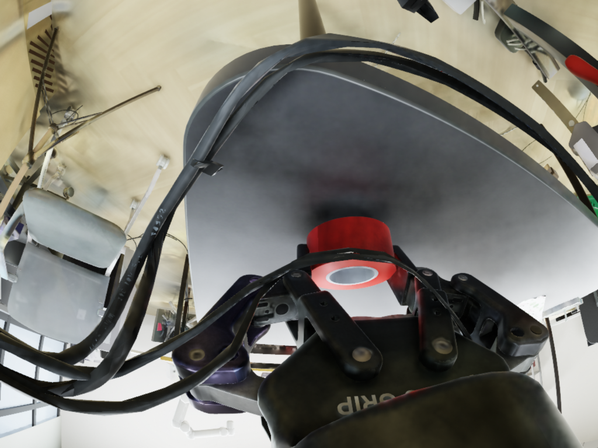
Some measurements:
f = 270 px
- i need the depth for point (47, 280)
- 82.5 cm
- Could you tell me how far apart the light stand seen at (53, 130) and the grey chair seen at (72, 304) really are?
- 75.7 cm
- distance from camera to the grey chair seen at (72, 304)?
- 88.2 cm
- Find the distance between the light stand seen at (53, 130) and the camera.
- 56.4 cm
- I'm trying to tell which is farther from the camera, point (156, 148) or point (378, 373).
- point (156, 148)
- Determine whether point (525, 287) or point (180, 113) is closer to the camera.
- point (525, 287)
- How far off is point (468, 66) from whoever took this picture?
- 69.7 cm
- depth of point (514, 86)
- 72.0 cm
